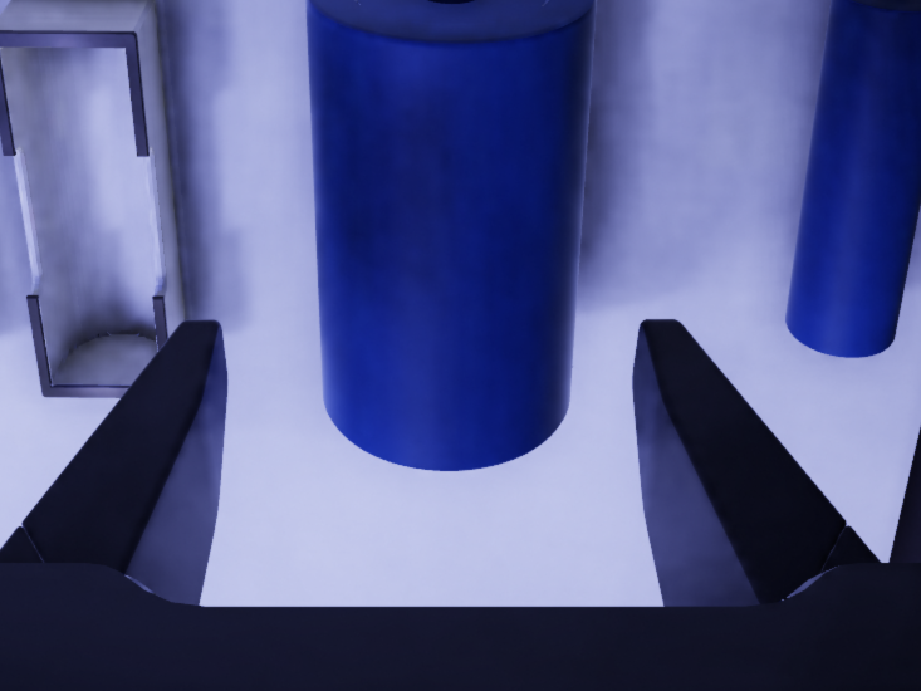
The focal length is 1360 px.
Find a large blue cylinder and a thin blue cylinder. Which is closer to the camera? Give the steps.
Large blue cylinder: pixel (402, 123), depth: about 14.5 cm
Thin blue cylinder: pixel (872, 204), depth: about 17.0 cm
Comparison: 14.5 < 17.0
Closer to the camera: large blue cylinder
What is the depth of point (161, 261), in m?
0.181
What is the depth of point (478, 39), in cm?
14.1
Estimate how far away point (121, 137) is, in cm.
18.2
